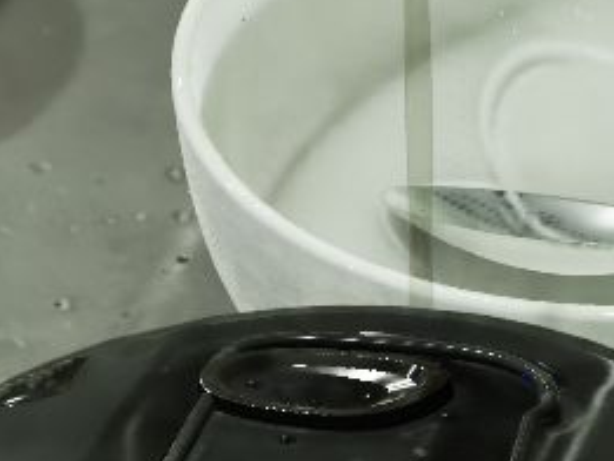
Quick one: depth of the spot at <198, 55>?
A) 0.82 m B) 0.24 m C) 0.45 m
A
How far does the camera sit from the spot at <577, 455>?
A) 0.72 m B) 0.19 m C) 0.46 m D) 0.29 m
C
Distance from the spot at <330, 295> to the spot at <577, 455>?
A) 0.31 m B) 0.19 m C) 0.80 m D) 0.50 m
A
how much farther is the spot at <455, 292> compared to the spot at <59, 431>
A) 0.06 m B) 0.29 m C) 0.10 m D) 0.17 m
B
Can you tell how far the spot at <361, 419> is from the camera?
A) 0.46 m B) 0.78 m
A
